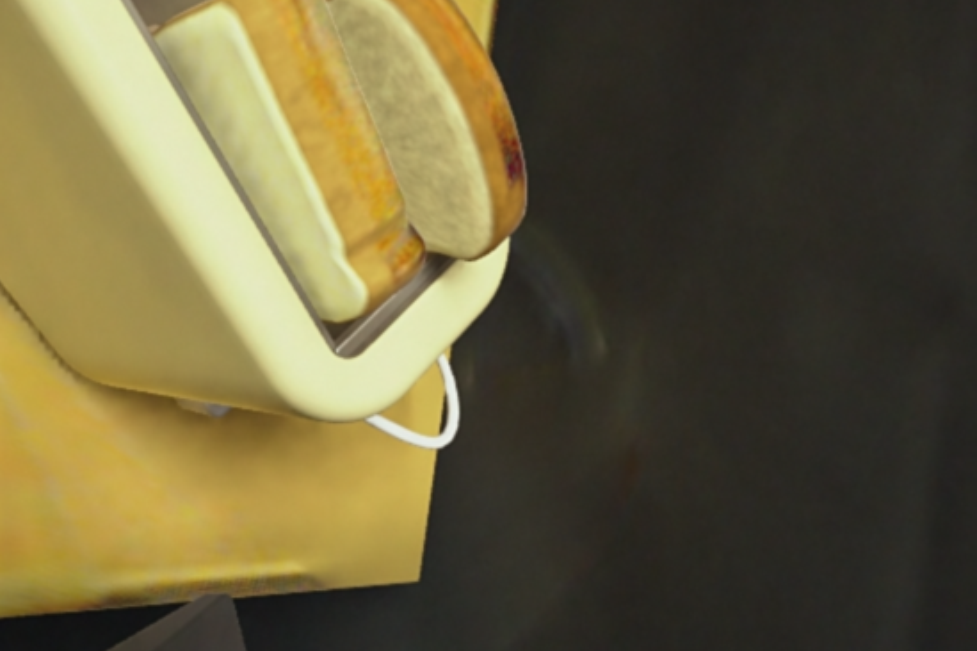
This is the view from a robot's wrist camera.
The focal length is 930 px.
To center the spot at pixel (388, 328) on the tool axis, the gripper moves 7 cm left and 6 cm down.
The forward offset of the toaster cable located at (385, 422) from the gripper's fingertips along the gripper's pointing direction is 26 cm.
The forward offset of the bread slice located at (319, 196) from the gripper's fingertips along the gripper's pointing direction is 17 cm.
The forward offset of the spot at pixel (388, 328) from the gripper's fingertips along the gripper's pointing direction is 21 cm.
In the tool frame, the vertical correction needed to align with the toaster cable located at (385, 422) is 13 cm down.
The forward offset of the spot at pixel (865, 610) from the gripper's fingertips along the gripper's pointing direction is 18 cm.
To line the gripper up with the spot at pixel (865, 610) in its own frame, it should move 10 cm right and 16 cm down.
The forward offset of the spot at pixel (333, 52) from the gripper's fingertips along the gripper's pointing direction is 19 cm.
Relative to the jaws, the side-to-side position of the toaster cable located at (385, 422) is 9 cm left.
